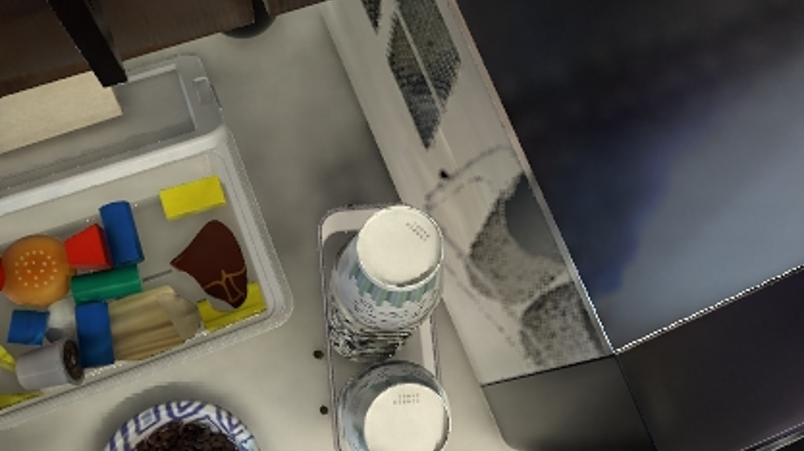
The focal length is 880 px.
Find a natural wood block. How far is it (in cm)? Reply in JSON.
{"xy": [157, 336], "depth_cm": 85.2}
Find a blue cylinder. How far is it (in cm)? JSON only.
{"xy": [120, 216], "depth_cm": 85.4}
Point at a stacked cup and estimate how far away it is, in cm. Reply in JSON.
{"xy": [378, 282], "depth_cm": 57.9}
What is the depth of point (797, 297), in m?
0.518
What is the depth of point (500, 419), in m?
0.875
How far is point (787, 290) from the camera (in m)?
0.518
